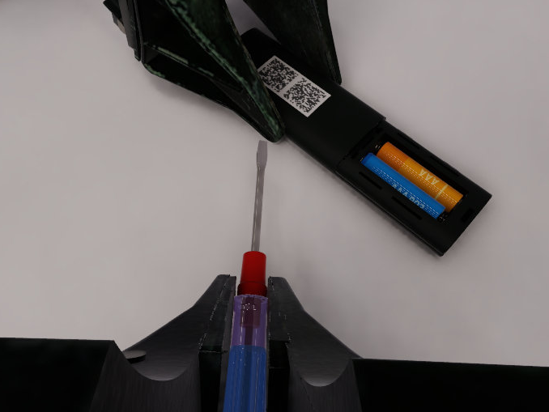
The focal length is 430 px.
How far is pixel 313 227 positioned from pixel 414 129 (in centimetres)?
7.7

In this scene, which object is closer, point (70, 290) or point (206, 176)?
point (70, 290)

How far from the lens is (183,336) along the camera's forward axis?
0.292 feet

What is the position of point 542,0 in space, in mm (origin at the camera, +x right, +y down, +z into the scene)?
(163, -125, 264)

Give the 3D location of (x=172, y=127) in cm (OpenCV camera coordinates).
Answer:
(-5.4, -4.2, 23.1)

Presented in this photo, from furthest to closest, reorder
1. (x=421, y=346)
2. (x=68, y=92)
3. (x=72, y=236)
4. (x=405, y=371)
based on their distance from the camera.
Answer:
(x=68, y=92) → (x=72, y=236) → (x=421, y=346) → (x=405, y=371)

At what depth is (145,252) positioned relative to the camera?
0.664 ft

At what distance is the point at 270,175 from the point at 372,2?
135mm

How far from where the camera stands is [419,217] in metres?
0.19

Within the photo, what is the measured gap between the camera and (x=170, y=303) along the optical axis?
192 mm

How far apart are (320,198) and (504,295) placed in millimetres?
92

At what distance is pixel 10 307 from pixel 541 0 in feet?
1.10

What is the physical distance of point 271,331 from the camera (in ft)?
0.30

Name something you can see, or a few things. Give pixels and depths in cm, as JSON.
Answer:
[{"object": "orange battery", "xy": [420, 177], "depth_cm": 20.1}]

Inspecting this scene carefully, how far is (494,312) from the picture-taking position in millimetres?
188

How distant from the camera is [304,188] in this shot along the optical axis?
0.21 meters

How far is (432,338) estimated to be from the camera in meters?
0.18

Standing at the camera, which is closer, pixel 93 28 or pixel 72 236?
pixel 72 236
